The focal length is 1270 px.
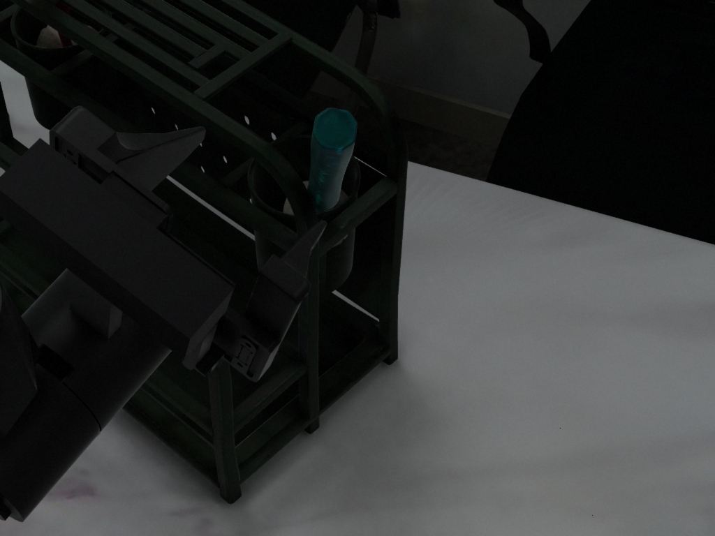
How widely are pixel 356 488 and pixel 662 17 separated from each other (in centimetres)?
102.0

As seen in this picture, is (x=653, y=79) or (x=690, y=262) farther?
(x=653, y=79)

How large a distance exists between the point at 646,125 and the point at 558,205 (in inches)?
19.66

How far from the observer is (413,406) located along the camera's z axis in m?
0.96

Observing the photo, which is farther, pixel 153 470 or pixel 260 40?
pixel 153 470

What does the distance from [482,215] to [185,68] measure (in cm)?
37.1

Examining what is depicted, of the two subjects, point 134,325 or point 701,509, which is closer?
point 134,325

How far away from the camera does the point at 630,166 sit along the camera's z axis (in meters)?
1.51

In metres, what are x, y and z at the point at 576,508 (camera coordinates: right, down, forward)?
(0.156, 0.172, 0.906)

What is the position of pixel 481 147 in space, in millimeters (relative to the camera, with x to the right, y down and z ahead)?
(214, -208, 2186)

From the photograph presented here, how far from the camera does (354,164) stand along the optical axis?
2.751 feet

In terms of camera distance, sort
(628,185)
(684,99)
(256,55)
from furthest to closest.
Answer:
(684,99) → (628,185) → (256,55)

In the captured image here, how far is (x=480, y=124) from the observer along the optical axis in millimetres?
2166

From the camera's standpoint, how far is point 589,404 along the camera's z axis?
3.172 feet

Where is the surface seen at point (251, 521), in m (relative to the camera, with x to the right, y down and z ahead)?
(-0.074, 0.178, 0.891)

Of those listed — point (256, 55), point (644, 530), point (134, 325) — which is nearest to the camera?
point (134, 325)

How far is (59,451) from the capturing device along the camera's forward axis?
0.50 m

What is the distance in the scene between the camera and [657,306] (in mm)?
1033

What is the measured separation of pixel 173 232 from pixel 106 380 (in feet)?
1.81

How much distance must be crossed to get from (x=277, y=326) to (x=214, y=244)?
510mm

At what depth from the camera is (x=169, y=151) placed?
0.60m

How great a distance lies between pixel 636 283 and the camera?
1050 millimetres

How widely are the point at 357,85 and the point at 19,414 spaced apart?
1.303 ft
